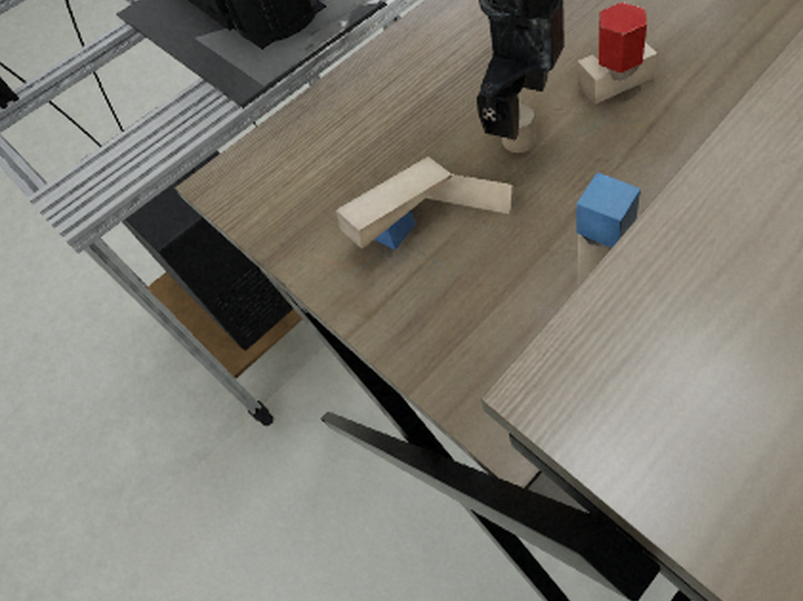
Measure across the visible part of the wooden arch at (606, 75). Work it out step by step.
True span ≈ 6.9 cm
Opposite edges: (577, 83), (655, 64)
Span in pixels = sqrt((655 - 577)^2 + (83 - 64)^2) = 80 px
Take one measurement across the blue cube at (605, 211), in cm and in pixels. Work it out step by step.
True span ≈ 3.8 cm
Opposite edges: (594, 239), (618, 181)
Span in pixels = sqrt((618 - 594)^2 + (239 - 181)^2) = 63 px
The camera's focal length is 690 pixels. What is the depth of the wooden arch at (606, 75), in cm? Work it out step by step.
Depth = focal length * true span / span in pixels = 690 * 6.9 / 80 = 59.5 cm
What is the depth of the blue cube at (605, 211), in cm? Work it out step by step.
Depth = focal length * true span / span in pixels = 690 * 3.8 / 63 = 41.6 cm
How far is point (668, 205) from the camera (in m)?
0.375
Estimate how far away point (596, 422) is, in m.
0.313
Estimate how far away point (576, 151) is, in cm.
58.3
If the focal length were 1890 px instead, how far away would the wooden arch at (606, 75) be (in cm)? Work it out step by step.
Depth = focal length * true span / span in pixels = 1890 * 6.9 / 80 = 163.0 cm
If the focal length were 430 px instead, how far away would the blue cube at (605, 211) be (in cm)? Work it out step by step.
Depth = focal length * true span / span in pixels = 430 * 3.8 / 63 = 25.9 cm
